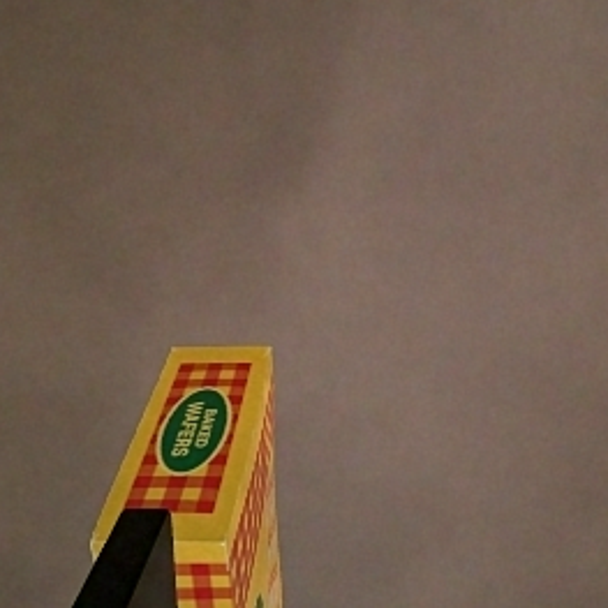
Input: Test item: indicate whether pixel <162, 301> is located left or right of the gripper.
Output: left
Input: What's the remaining forward stroke to pixel <40, 206> in mm?
Output: 398
Input: Right or left: which way to slide the gripper toward pixel <40, 206>?
Output: left
Input: aligned with pixel <447, 264> within 30 mm?
Output: no
